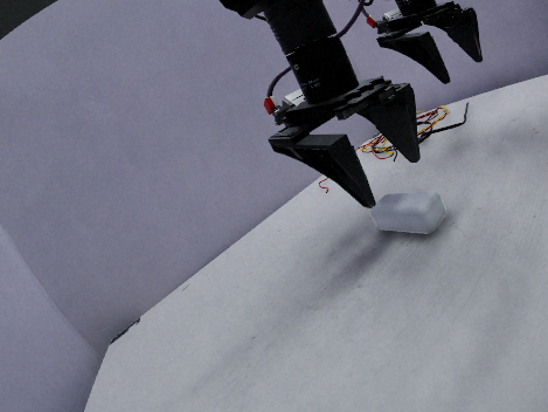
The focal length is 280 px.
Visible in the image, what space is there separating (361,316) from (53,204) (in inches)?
29.16

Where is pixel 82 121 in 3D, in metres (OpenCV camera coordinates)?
(-0.507, -0.225, 0.584)

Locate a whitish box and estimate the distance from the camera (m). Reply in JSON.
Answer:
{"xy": [404, 212], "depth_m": 0.256}

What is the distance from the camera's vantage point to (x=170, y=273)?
0.674 m

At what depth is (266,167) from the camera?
30.55 inches

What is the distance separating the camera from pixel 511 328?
0.108m

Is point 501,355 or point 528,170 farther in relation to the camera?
point 528,170

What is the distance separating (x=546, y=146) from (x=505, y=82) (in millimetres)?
491

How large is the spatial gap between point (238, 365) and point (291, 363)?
0.218ft

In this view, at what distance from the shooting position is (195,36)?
27.34 inches

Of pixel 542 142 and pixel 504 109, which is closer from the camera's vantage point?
pixel 542 142

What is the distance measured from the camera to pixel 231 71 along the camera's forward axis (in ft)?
2.422

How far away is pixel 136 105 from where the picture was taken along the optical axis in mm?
640

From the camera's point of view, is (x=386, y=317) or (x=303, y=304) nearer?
(x=386, y=317)

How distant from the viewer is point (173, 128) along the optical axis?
680 millimetres

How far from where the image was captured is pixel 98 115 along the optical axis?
601 mm

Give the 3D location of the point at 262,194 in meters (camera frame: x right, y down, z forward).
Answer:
(-0.033, -0.031, 0.770)

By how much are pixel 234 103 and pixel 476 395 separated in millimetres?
788
